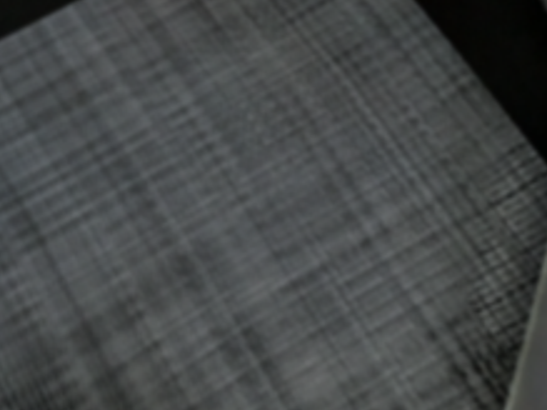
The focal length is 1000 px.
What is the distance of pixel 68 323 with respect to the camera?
0.23 meters

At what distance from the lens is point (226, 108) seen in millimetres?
242

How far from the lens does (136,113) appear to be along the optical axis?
0.25 meters

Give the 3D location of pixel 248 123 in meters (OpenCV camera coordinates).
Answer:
(-0.005, -0.019, 0.239)

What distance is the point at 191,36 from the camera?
0.837ft

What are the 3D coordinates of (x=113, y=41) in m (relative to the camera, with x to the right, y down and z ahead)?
(-0.039, -0.040, 0.260)

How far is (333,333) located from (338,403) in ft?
0.05

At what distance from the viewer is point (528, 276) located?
0.668 ft

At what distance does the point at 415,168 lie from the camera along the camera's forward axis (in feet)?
0.73

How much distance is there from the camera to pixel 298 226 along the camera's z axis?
22.3 cm

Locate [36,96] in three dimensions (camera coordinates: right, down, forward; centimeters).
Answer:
(-5.7, -2.6, 25.8)

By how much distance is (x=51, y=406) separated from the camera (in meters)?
0.22

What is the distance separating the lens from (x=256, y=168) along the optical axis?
23.3 centimetres
